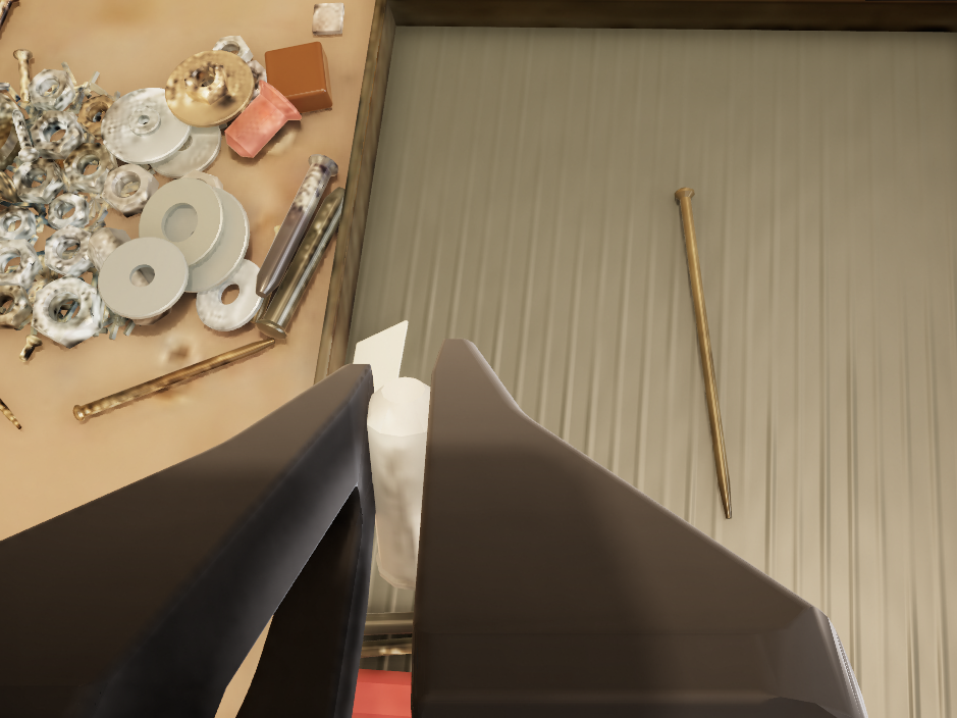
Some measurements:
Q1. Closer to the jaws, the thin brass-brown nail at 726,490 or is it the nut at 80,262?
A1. thin brass-brown nail

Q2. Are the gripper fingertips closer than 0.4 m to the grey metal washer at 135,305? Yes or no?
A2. yes

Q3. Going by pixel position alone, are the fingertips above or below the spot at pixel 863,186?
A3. below

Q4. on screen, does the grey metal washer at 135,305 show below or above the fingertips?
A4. above

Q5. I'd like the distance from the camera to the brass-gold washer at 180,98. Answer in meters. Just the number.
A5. 0.295

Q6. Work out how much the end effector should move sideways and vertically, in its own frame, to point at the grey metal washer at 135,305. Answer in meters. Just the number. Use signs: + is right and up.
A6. (-0.077, -0.061)

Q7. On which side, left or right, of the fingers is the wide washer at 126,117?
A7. left

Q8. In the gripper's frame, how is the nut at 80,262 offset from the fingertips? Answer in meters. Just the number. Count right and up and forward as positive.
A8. (-0.095, -0.059, 0.145)

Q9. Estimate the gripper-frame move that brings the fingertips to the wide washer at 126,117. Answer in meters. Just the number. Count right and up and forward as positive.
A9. (-0.088, -0.033, 0.175)

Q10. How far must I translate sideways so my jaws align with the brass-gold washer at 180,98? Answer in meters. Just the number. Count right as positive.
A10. -0.074

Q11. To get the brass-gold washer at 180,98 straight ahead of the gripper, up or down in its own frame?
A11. down

